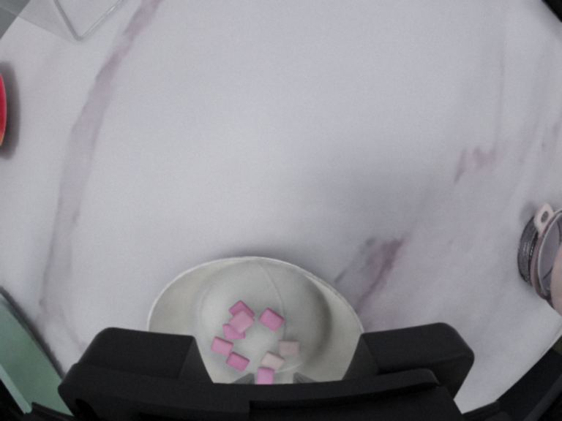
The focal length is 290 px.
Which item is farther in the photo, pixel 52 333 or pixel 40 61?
pixel 52 333

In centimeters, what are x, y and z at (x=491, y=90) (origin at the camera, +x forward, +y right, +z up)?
(16.3, 15.5, 8.9)

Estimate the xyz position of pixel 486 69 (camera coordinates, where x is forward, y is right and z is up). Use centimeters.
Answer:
(16.2, 15.4, 10.6)

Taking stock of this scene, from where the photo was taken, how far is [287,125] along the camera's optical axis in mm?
174

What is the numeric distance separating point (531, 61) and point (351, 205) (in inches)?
8.16

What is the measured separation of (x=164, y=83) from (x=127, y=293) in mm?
154

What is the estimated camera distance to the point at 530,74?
158mm

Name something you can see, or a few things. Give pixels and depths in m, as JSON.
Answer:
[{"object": "pale candy", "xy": [284, 349], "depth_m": 0.180}, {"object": "pink candy", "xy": [217, 346], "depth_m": 0.181}]

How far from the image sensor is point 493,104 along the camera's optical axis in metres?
0.164

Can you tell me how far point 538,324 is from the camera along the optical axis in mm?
179

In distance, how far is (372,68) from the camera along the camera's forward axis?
0.167 meters

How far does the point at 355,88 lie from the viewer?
17.0 cm

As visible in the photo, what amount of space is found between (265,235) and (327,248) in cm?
4.0

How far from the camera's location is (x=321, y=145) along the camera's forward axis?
0.572 ft

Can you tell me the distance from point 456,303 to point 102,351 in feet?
0.716

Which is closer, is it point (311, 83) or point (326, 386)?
point (326, 386)

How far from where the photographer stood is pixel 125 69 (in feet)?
0.574

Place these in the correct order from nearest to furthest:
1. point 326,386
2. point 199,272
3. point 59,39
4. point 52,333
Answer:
1. point 326,386
2. point 199,272
3. point 59,39
4. point 52,333
